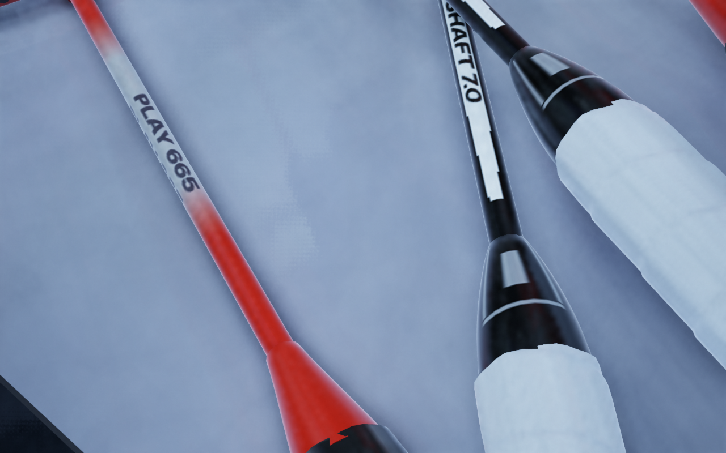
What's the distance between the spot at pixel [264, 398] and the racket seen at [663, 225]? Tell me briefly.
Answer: Estimated: 105 mm.
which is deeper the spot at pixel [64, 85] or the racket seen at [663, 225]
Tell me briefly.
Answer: The spot at pixel [64, 85], by depth.
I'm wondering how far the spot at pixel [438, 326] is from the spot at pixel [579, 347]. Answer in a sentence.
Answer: I'd say 64 mm.
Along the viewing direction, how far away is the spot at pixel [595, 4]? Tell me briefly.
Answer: Close to 346 mm.
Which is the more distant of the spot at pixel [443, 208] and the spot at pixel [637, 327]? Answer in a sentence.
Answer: The spot at pixel [443, 208] is further.
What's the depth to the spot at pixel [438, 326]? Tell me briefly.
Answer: Roughly 282 mm.
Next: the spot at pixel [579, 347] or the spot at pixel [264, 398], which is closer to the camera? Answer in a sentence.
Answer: That's the spot at pixel [579, 347].
